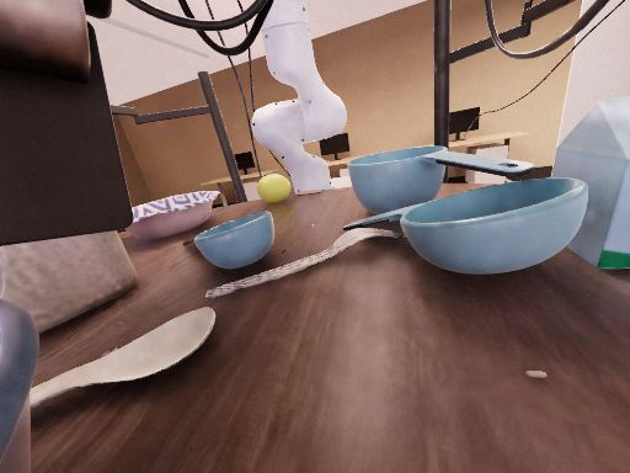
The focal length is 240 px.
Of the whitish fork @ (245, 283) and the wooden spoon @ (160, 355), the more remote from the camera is the whitish fork.
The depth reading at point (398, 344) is 4.0 inches.
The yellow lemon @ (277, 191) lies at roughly 14.9 inches from the camera.
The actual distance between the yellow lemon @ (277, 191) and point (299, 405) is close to 12.8 inches.
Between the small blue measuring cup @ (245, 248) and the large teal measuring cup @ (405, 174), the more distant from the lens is the large teal measuring cup.
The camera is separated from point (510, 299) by 4.5 inches.
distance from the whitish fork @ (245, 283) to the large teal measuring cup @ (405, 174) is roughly 6.0 inches
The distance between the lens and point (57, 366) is 5.0 inches.
